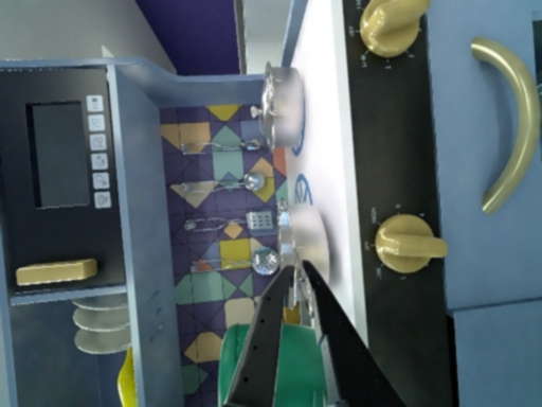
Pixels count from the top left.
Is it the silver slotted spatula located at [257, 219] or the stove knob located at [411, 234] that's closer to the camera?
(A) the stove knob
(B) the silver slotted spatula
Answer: A
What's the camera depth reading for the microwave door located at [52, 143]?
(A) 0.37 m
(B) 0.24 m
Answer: B
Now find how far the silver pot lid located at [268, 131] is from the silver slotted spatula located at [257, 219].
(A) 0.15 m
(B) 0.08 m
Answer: A
